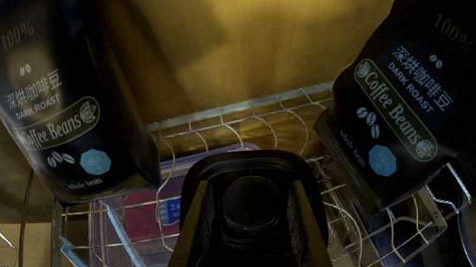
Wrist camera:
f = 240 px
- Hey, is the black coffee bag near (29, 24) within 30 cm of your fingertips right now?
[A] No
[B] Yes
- B
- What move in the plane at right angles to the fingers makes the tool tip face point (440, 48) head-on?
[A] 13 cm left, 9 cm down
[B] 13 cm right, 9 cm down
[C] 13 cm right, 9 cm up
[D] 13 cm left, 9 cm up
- C
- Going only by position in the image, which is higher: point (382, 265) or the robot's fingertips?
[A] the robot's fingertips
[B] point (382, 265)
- A
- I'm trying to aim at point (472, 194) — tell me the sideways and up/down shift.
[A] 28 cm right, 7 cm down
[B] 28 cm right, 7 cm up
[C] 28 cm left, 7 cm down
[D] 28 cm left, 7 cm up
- A
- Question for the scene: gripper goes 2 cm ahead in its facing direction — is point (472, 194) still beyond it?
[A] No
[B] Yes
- B
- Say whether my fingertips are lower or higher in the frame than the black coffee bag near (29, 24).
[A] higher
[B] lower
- B
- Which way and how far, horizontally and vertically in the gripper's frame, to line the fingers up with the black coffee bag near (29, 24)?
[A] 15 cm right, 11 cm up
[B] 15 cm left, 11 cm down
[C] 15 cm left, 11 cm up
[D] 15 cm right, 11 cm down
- C
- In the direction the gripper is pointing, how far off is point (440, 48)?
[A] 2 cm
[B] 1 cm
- A
